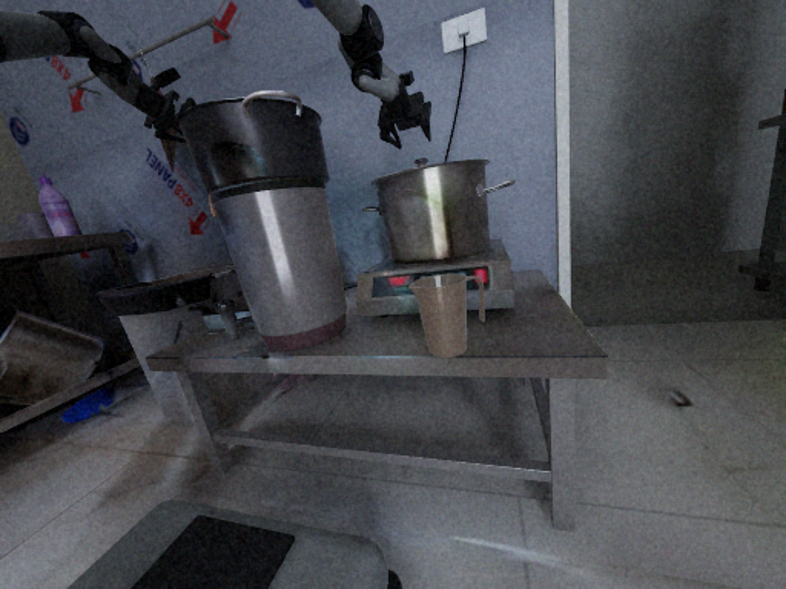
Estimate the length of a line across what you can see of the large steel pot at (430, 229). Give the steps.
Physical size ≈ 21.8 cm
Edges: (431, 167), (453, 258)
Size in pixels = √((453 − 431)² + (258 − 167)²) = 94 px
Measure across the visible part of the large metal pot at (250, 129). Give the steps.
Physical size ≈ 23.9 cm
Edges: (187, 146), (320, 134)
Size in pixels = √((320 − 187)² + (146 − 134)²) = 134 px
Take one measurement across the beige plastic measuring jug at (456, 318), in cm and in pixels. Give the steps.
Physical size ≈ 13.8 cm
Edges: (442, 274), (466, 349)
Size in pixels = √((466 − 442)² + (349 − 274)²) = 79 px
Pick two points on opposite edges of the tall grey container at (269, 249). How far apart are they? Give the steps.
Physical size ≈ 33.9 cm
Edges: (259, 181), (287, 351)
Size in pixels = √((287 − 259)² + (351 − 181)²) = 172 px
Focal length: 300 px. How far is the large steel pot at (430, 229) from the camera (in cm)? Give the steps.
Depth = focal length × physical size / size in pixels = 300 × 21.8 / 94 = 69.6 cm
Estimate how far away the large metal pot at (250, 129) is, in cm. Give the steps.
Depth = focal length × physical size / size in pixels = 300 × 23.9 / 134 = 53.5 cm
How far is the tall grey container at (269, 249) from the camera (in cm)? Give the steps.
Depth = focal length × physical size / size in pixels = 300 × 33.9 / 172 = 59.1 cm
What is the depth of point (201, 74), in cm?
109.3
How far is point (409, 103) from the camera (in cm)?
62.8
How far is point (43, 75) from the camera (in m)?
1.291
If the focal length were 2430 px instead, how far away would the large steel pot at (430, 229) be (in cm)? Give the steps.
Depth = focal length × physical size / size in pixels = 2430 × 21.8 / 94 = 563.6 cm
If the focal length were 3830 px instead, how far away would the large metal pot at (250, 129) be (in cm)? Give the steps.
Depth = focal length × physical size / size in pixels = 3830 × 23.9 / 134 = 683.1 cm
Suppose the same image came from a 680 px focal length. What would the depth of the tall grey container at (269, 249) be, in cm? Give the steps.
Depth = focal length × physical size / size in pixels = 680 × 33.9 / 172 = 134.0 cm
